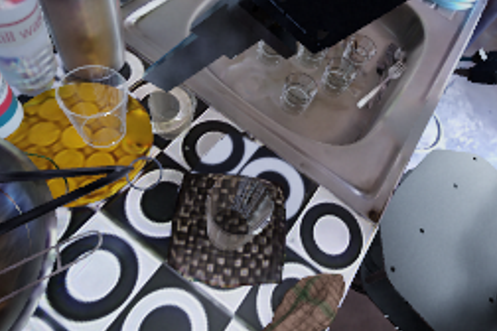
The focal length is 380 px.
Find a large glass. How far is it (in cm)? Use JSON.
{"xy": [231, 199], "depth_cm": 46.3}
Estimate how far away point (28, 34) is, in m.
0.411
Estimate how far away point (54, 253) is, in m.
0.343
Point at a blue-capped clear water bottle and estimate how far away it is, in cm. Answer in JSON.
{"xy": [12, 2], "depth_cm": 37.6}
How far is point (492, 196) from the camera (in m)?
1.130
